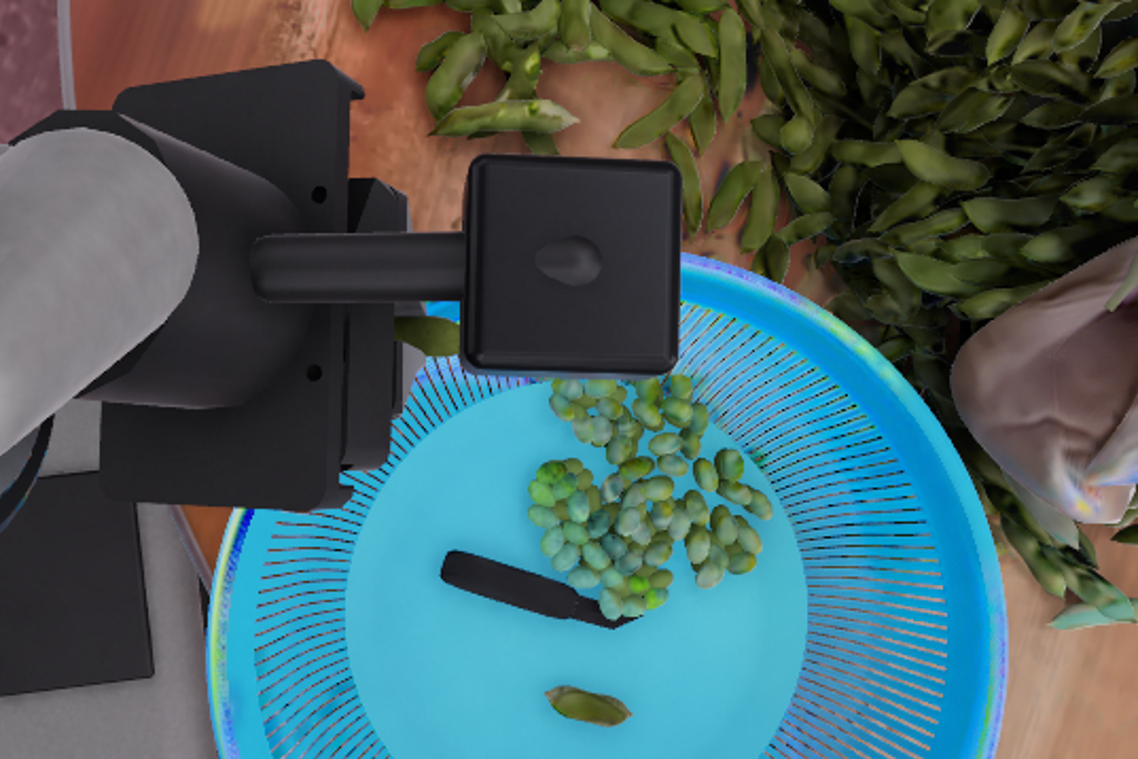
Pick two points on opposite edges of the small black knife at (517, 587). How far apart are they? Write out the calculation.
Real size ≈ 8.5 cm
Opposite edges: (443, 564), (629, 622)
Size in the image = √((629 - 443)² + (622 - 564)²) = 195 px
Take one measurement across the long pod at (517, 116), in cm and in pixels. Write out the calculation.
Real size ≈ 5.8 cm
Opposite edges: (439, 121), (573, 114)
Size in the image = √((573 - 439)² + (121 - 114)²) = 134 px
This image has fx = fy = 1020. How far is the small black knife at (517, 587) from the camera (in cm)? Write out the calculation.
Distance = focal length × real size / size in the image = 1020 × 8.5 / 195 = 44.5 cm
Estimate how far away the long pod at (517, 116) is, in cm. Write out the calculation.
Distance = focal length × real size / size in the image = 1020 × 5.8 / 134 = 44.1 cm
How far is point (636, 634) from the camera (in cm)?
44.8
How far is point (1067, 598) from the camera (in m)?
0.462
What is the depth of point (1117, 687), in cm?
46.2
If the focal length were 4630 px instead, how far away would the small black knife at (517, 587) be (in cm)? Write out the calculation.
Distance = focal length × real size / size in the image = 4630 × 8.5 / 195 = 201.8 cm
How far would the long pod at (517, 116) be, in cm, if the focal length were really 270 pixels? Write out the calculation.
Distance = focal length × real size / size in the image = 270 × 5.8 / 134 = 11.7 cm
